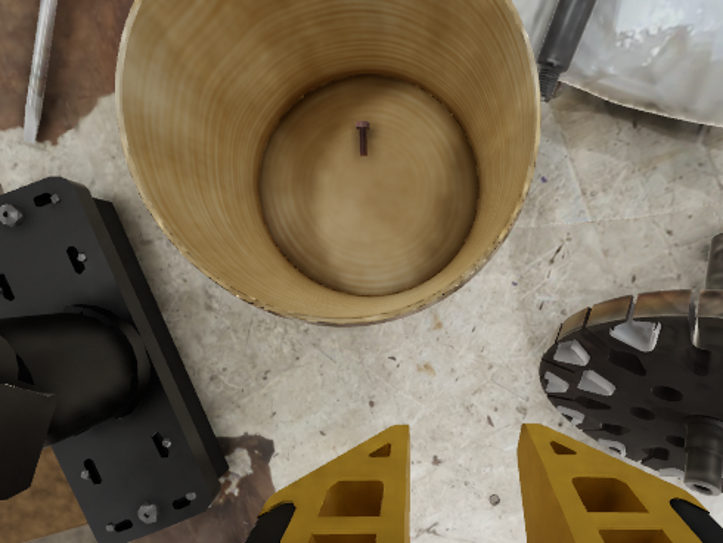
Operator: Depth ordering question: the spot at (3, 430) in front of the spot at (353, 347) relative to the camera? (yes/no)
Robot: yes
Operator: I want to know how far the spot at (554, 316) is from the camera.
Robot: 22.1 cm
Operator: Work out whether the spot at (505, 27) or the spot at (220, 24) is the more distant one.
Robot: the spot at (220, 24)
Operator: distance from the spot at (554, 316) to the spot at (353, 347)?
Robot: 13.1 cm
